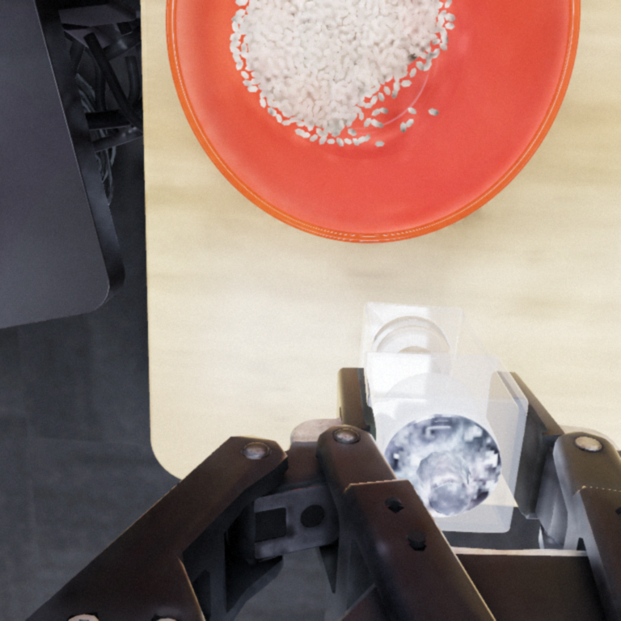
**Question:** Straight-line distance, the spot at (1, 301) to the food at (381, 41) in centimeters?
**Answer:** around 23 cm

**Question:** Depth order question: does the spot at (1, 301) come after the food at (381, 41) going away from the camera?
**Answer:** yes

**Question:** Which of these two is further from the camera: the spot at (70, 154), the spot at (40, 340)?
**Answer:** the spot at (40, 340)

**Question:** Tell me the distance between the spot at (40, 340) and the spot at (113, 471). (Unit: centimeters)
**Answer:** around 30 cm

